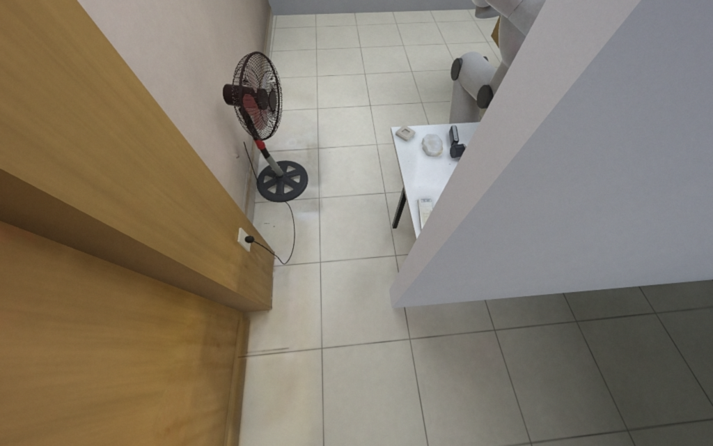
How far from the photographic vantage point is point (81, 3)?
0.682 meters

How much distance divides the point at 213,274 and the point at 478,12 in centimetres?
130.6

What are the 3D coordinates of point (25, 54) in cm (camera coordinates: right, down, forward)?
(-53.2, -27.0, 39.7)

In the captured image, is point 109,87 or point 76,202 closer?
point 76,202

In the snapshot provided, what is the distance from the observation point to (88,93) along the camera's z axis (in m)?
0.494

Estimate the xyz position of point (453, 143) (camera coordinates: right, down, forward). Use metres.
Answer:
(0.427, -0.347, 1.084)

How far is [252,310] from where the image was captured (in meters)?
1.465

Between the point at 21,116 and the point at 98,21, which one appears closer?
the point at 21,116

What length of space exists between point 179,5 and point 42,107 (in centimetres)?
114.4

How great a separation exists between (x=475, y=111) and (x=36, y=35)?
161.5cm

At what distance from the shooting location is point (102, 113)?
519mm

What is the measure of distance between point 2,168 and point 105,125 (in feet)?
0.686

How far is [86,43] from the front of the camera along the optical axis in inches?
19.59

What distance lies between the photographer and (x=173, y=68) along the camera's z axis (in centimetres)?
106.4

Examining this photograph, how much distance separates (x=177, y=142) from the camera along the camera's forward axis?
754mm

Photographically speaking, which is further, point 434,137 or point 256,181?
point 256,181

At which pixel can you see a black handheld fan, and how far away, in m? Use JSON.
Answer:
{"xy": [453, 134], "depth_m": 1.090}

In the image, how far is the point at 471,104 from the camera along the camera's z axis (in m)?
1.401
